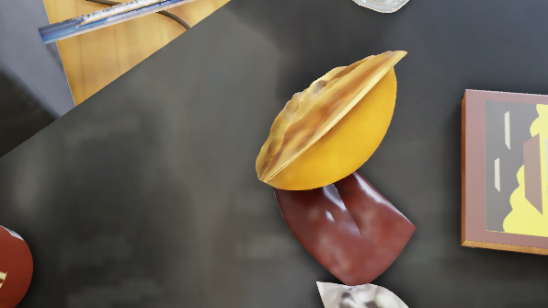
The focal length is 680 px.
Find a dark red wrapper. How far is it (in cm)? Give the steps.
Location: (331, 229)
Edge pixels: (307, 250), (371, 184)
Apparent size = sqrt((371 - 307)**2 + (250 - 184)**2) = 92 px
Actual size ~ 6.4 cm
Distance = focal length * actual size / apparent size = 680 * 6.4 / 92 = 47.3 cm
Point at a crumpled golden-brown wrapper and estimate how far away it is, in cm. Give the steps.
Location: (351, 131)
Edge pixels: (257, 176), (396, 86)
Apparent size = sqrt((396 - 257)**2 + (176 - 86)**2) = 166 px
Actual size ~ 10.8 cm
Distance = focal length * actual size / apparent size = 680 * 10.8 / 166 = 44.2 cm
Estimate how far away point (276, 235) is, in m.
0.48
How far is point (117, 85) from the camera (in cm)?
54.5
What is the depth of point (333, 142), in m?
0.42
